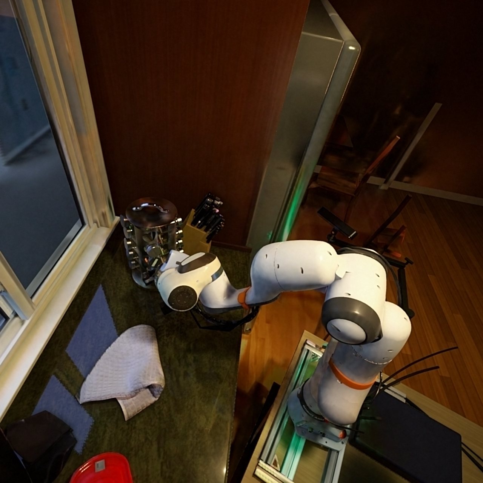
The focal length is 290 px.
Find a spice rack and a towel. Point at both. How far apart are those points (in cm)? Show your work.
Spice rack: pixel (138, 214), depth ≈ 98.0 cm
Towel: pixel (142, 385), depth ≈ 86.2 cm
Difference in the image plane ≈ 51.8 cm
Depth difference = 98.0 - 86.2 = 11.8 cm
Total distance = √(difference in the image plane² + depth difference²) = √(51.8² + 11.8²) = 53.1 cm
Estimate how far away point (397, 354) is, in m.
2.166
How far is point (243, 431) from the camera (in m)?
1.681
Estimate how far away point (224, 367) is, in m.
1.008
